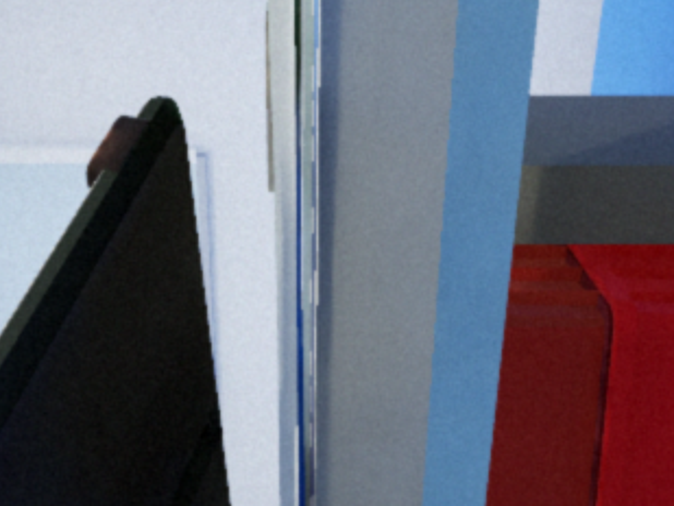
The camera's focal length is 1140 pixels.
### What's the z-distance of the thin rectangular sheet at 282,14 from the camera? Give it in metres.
0.33 meters

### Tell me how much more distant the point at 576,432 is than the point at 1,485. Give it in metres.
1.51 meters

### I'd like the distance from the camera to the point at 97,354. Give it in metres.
0.33 meters

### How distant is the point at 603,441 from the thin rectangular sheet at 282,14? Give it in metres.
1.54 meters

